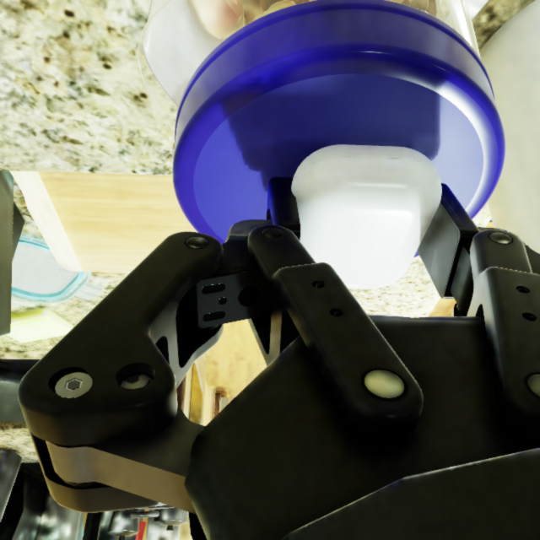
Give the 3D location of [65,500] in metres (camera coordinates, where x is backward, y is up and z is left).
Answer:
(-0.089, -0.040, 0.036)

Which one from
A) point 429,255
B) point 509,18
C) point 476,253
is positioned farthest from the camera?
point 509,18

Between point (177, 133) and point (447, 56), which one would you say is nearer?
point (447, 56)

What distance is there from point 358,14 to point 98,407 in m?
0.12

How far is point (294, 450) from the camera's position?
7.5 centimetres

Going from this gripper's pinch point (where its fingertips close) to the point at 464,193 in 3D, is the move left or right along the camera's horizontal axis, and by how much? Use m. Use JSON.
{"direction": "right", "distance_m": 0.041}

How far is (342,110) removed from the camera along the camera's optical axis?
15.0 centimetres

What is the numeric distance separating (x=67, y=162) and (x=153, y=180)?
15.8 cm

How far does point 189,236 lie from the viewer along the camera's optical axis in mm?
122

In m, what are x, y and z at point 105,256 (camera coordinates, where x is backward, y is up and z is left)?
(-0.688, 0.017, 0.219)

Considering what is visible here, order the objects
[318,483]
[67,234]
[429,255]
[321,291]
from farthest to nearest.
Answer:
[67,234], [429,255], [321,291], [318,483]

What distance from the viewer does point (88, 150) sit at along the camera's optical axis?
0.40m

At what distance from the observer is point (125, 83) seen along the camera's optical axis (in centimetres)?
34.7

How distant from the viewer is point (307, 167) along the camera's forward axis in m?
0.14

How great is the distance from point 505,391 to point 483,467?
39 millimetres

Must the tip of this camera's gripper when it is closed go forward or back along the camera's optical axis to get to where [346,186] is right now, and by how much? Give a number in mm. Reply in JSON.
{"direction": "back", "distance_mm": 32}

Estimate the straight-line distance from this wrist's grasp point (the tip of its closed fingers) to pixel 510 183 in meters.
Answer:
0.15

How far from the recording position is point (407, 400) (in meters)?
0.07

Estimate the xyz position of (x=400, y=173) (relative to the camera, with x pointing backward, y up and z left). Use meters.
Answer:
(-0.141, 0.026, -0.036)

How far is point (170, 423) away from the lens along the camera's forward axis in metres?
0.08

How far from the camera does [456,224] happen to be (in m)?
0.14

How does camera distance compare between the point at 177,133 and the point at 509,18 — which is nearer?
the point at 177,133

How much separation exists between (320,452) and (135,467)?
29 millimetres

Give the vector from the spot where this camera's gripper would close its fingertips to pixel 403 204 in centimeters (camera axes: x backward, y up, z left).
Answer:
(3.0, -0.4, -0.9)

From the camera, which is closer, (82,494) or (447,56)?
(82,494)

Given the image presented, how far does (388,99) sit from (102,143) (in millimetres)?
298

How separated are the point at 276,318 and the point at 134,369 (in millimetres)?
34
